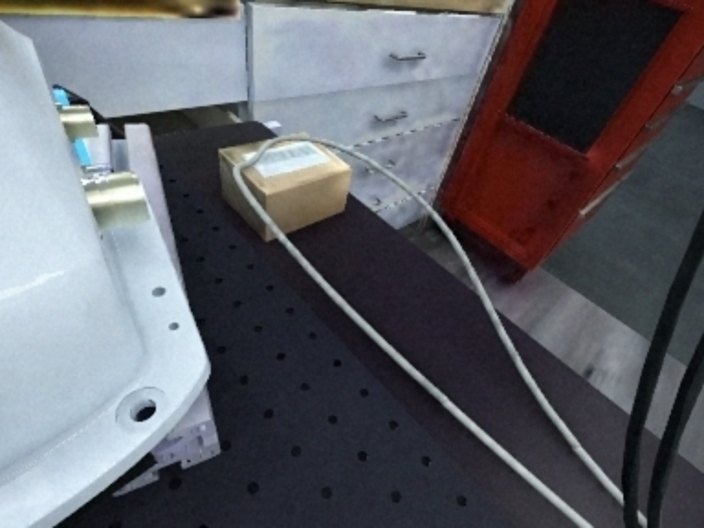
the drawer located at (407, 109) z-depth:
94 centimetres.
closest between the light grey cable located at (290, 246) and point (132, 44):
The light grey cable located at (290, 246).
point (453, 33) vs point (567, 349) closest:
Point (453, 33).
